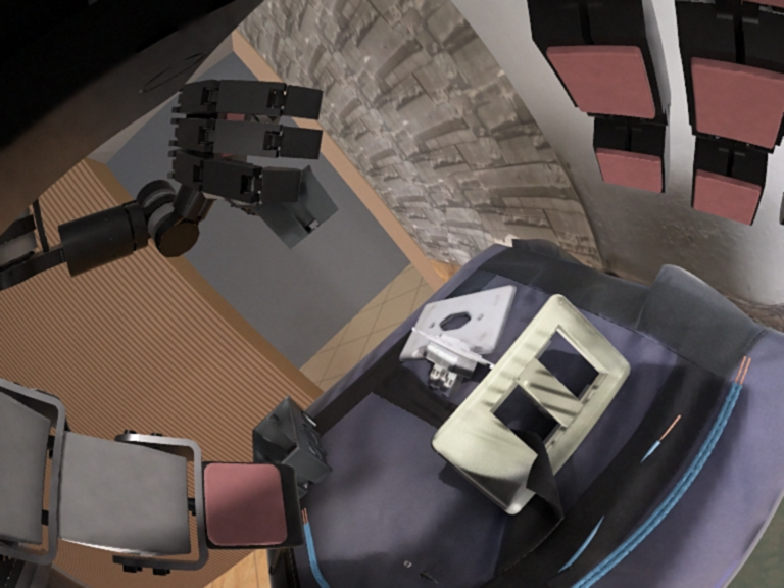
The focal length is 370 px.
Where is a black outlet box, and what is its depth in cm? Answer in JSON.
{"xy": [320, 204], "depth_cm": 30.5}
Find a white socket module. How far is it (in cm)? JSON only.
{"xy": [456, 355], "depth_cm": 28.0}
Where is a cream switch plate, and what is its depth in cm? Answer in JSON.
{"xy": [493, 462], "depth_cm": 18.3}
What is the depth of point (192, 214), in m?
0.61
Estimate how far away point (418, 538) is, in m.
0.20
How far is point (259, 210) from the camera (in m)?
0.29
